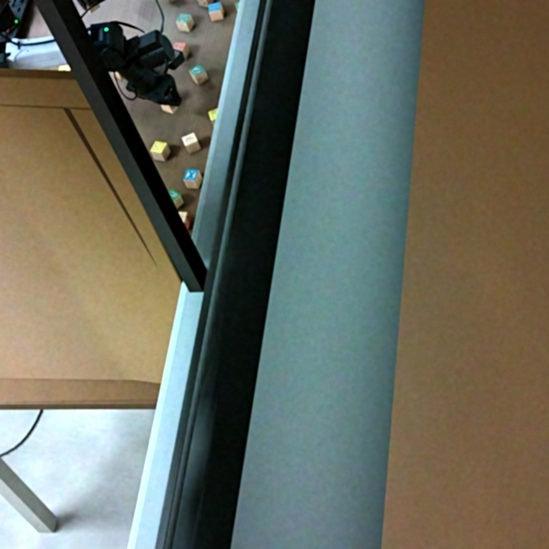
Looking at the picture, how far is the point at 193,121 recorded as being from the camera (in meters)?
2.79

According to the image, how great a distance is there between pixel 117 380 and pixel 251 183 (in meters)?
0.54

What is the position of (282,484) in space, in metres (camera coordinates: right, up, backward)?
(0.013, -0.354, -2.040)

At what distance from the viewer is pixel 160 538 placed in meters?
1.76

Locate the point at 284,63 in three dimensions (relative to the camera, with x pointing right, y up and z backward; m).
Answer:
(0.018, 0.404, -2.314)

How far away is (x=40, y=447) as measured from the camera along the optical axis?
10.727 feet

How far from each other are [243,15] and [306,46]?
14.9 centimetres

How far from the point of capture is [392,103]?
3.23 metres

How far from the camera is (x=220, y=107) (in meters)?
2.29

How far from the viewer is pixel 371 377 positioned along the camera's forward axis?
281.9 centimetres

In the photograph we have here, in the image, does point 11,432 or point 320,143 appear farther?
point 11,432

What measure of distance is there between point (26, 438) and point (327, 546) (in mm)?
1234

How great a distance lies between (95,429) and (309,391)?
3.854ft

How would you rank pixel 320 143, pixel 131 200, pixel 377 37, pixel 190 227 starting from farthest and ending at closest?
pixel 377 37 → pixel 190 227 → pixel 320 143 → pixel 131 200

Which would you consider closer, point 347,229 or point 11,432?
point 347,229

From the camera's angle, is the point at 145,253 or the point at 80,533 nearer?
the point at 145,253

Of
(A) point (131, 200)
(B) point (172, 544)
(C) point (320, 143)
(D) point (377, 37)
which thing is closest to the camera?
(B) point (172, 544)

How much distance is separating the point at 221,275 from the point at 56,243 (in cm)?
28.9

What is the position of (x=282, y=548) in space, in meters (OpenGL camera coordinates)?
(0.013, -0.459, -2.025)

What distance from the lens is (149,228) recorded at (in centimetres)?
195.2

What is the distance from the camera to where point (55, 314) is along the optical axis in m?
2.26

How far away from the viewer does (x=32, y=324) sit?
2304 millimetres

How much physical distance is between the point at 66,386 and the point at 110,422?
0.83 metres
